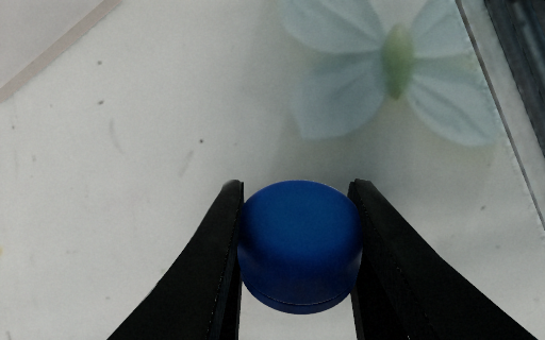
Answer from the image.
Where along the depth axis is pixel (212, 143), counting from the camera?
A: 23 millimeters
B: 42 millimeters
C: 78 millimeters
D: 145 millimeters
D

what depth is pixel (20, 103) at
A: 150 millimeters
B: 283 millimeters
A

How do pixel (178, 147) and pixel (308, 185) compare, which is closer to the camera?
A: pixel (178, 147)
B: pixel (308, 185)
B

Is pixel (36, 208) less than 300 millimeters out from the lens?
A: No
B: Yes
B

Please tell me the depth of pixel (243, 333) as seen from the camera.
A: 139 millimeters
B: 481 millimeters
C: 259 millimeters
A

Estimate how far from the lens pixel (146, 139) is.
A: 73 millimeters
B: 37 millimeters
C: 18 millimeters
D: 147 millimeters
D

